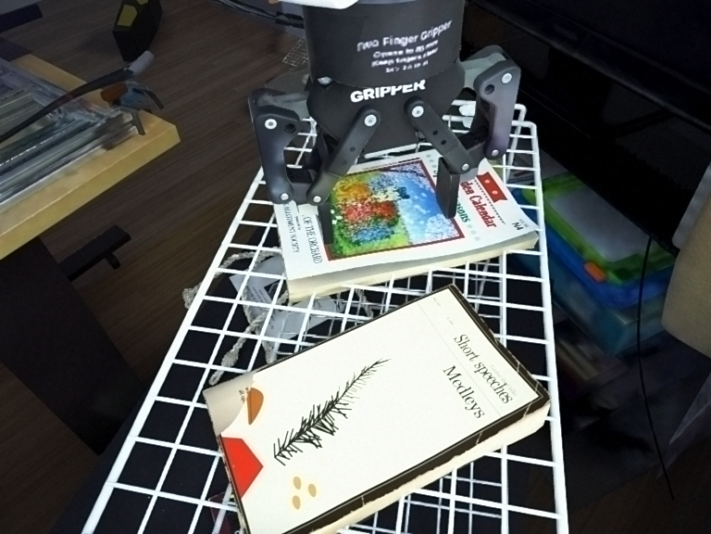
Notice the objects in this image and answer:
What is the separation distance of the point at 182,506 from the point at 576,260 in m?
0.743

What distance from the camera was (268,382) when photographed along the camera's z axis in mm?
317

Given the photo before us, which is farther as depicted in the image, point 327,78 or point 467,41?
point 467,41

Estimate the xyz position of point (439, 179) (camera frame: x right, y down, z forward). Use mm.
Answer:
(54, -57, 337)

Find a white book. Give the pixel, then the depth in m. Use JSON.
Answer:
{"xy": [343, 427], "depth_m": 0.293}

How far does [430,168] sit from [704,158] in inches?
28.12

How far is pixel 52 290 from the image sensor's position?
83.5cm

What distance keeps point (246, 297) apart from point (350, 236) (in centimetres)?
50.1

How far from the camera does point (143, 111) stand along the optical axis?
791 mm

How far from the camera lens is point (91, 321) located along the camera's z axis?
91.7 cm

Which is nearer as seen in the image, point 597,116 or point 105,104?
point 105,104

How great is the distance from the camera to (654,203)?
83.9 cm

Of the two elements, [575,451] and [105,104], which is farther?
[575,451]

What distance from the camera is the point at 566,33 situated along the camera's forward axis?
41.04 inches

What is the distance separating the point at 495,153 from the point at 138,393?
1.010 meters

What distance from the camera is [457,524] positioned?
0.617m

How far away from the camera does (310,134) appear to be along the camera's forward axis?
51.4 centimetres

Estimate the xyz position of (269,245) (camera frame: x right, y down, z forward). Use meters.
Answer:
(-0.159, -0.040, 0.963)

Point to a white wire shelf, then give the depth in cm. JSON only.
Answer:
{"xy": [228, 238], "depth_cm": 41.9}
